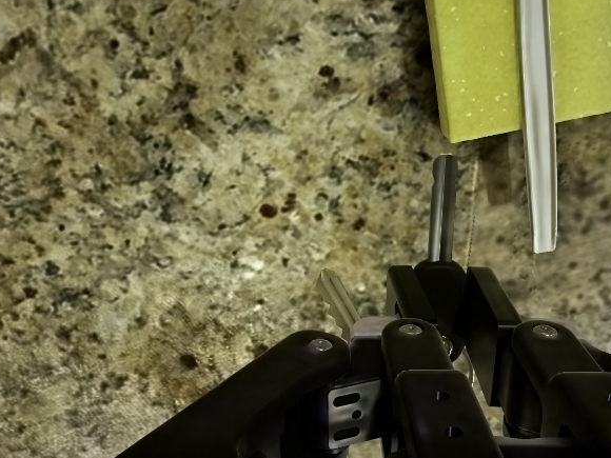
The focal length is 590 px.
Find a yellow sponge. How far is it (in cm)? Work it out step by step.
Position in the image: (462, 63)
Edges: (428, 31), (517, 20)
Apparent span = sqrt((517 - 428)^2 + (31 - 20)^2) = 90 px
Real span: about 3.1 cm
Distance from the camera = focal length * real span / apparent span = 590 * 3.1 / 90 = 20.3 cm
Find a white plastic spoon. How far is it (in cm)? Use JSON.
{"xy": [537, 139], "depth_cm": 21.9}
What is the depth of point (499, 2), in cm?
20.4
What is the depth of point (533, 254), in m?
0.26
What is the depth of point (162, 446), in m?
0.09
